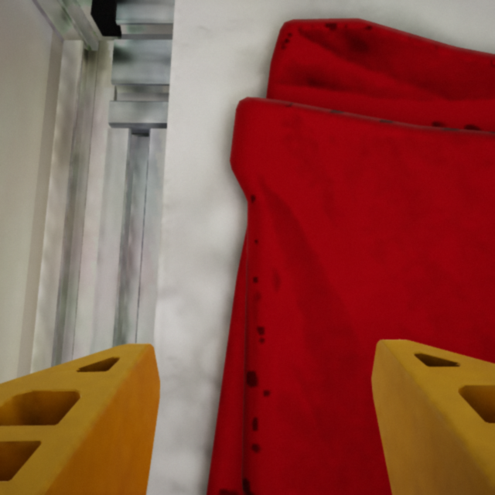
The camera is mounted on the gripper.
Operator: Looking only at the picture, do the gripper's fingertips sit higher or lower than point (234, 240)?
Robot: lower
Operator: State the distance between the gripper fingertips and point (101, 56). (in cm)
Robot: 19.9cm
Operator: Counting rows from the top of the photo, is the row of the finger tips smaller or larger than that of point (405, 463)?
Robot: smaller
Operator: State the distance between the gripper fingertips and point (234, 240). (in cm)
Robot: 8.0cm
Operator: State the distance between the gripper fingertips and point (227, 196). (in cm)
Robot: 8.9cm
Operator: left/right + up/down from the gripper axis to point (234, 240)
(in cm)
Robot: left: 1.0cm, down: 1.8cm
